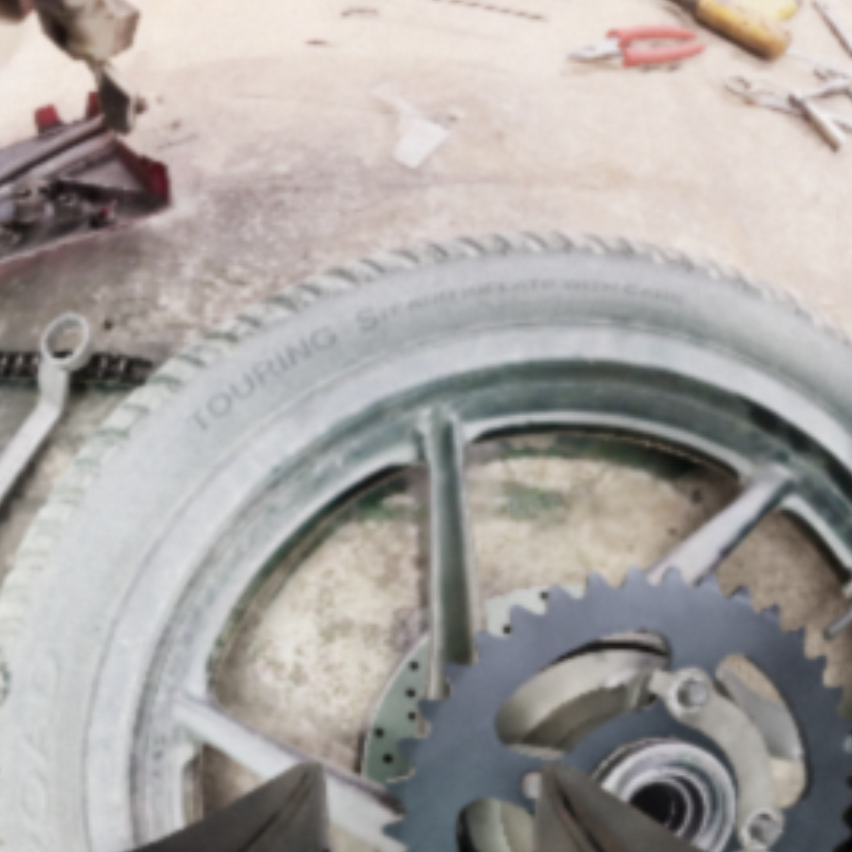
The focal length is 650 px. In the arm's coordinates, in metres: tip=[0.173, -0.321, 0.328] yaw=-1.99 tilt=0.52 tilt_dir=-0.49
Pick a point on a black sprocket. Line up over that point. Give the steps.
Black sprocket: at (457, 758)
Where the gripper would land: (414, 714)
Offset right in the picture ≈ 0.014 m
Offset up in the picture ≈ -0.010 m
Picture right, in the arm's axes = (cos(yaw), sin(yaw)) = (cos(-1.99), sin(-1.99)) = (-0.407, -0.913)
Picture up, in the arm's axes = (-sin(yaw), cos(yaw)) = (0.913, -0.407)
Move = offset right · picture right + offset up · picture up = 0.014 · (-0.407, -0.913) + (-0.010) · (0.913, -0.407) = (-0.015, -0.009) m
New position = tip + move = (0.173, -0.321) + (-0.015, -0.009) = (0.158, -0.330) m
Length of the move = √((-0.015)² + (-0.009)²) = 0.017 m
Already lined up (within 0.02 m)? 0.017 < 0.02, so yes
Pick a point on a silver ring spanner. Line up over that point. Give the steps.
Silver ring spanner: at (7, 464)
Where the gripper would land: (414, 714)
Offset right in the picture ≈ -0.290 m
Offset up in the picture ≈ 0.139 m
Picture right, in the arm's axes = (cos(yaw), sin(yaw)) = (cos(-1.99), sin(-1.99)) = (-0.407, -0.913)
Picture up, in the arm's axes = (-sin(yaw), cos(yaw)) = (0.913, -0.407)
Move = offset right · picture right + offset up · picture up = -0.290 · (-0.407, -0.913) + 0.139 · (0.913, -0.407) = (0.245, 0.208) m
New position = tip + move = (0.173, -0.321) + (0.245, 0.208) = (0.418, -0.113) m
Length of the move = √(0.245² + 0.208²) = 0.321 m
Already lined up (within 0.02 m)? 0.321 ≥ 0.02, so no
